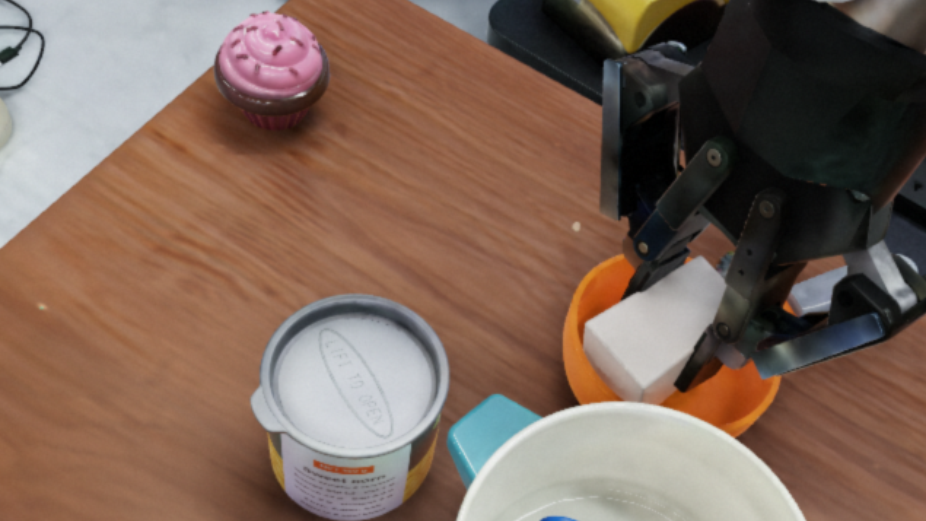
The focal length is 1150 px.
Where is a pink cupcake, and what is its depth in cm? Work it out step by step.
Position in the image: (276, 98)
Edges: (231, 30), (311, 105)
Size in the image = √((311 - 231)² + (105 - 30)²) = 110 px
Real size ≈ 4.6 cm
Distance from the camera = focal length × real size / size in the image = 1150 × 4.6 / 110 = 48.1 cm
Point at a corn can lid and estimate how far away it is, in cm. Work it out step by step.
Position in the image: (318, 355)
Edges: (265, 346), (443, 405)
Size in the image = √((443 - 265)² + (405 - 346)²) = 188 px
Real size ≈ 6.6 cm
Distance from the camera = focal length × real size / size in the image = 1150 × 6.6 / 188 = 40.4 cm
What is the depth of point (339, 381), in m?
0.408
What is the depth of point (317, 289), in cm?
48.8
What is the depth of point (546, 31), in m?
0.655
